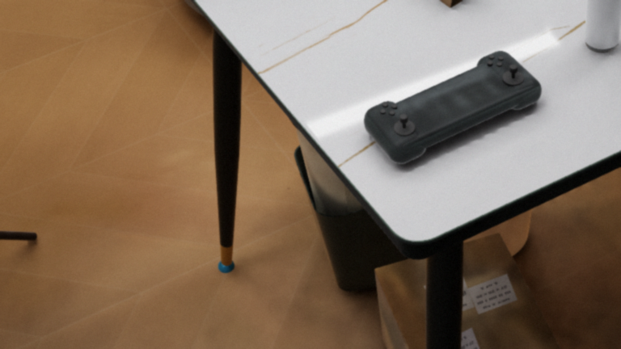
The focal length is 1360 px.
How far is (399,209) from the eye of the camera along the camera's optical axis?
154.3 centimetres

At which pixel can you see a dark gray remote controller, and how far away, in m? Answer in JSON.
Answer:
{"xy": [407, 133], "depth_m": 1.578}

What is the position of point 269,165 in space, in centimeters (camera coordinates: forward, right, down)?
(273.0, -8.2, -1.9)

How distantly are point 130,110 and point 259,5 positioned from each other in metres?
1.096

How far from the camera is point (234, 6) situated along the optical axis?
1.854 metres

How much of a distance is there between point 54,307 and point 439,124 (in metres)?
1.151

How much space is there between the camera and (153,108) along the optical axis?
289.2 cm

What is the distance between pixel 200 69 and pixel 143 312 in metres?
0.695

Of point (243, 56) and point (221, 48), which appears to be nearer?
point (243, 56)

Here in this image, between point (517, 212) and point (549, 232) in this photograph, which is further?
point (549, 232)

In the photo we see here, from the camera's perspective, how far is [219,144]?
226.9 cm

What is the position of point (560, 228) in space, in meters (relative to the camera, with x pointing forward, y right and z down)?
(2.529, 0.466, 0.100)

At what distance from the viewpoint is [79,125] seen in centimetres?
287.5

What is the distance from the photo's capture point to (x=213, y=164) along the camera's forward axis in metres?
2.747

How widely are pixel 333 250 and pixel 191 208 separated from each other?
1.351 ft

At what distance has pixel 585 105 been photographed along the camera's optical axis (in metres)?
1.639

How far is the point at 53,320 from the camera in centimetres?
248.5

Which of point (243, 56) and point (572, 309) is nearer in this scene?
point (243, 56)
